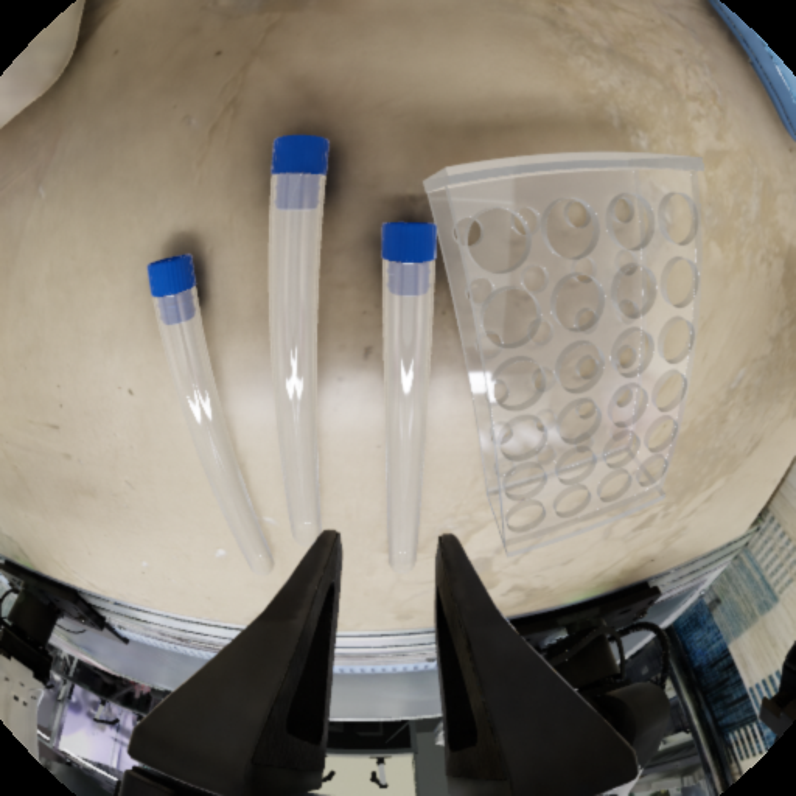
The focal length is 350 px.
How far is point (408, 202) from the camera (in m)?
0.09
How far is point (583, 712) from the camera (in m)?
0.03
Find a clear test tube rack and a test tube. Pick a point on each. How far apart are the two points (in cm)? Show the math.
Clear test tube rack: at (538, 498), depth ≈ 11.2 cm
Test tube: at (411, 398), depth ≈ 11.1 cm
Gap in the image plane ≈ 5.6 cm
Depth gap = 11.2 - 11.1 = 0.1 cm
Distance = √(gap in the image plane² + depth gap²) = √(5.6² + 0.1²) = 5.6 cm
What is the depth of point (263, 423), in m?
0.13
